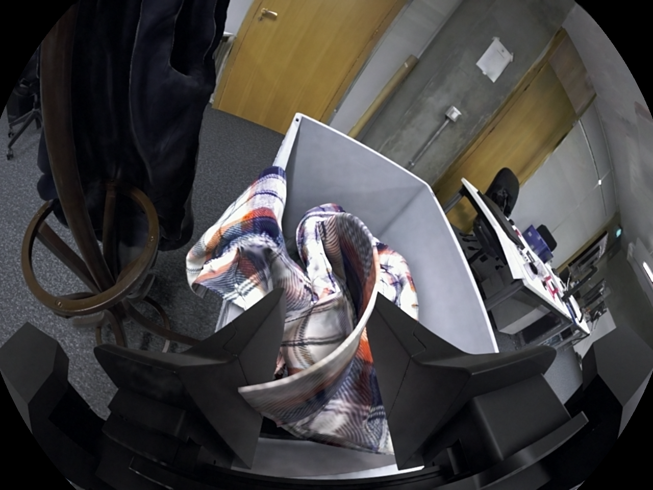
For the log: distance between the spot at x=103, y=225 and the brown coat rack at x=117, y=310 (cm)? A rough figure will do. Leave out the unit.
Answer: 21
Can you measure the spot at x=199, y=84 to the spot at x=307, y=119 (cm)? A rough figure will do. Leave out the unit.
Answer: 26
I'd like the distance from the camera to the brown coat rack at x=117, y=310. Give it in cm. A rough figure will do. Leave out the unit.
Answer: 40
I'm checking: the spot at x=212, y=60 further than 12 cm from the camera? (yes/no)
Answer: yes
Estimate the camera's range to the spot at x=319, y=466. Give it in cm. A rough figure will do. Leave out the unit.
Answer: 13
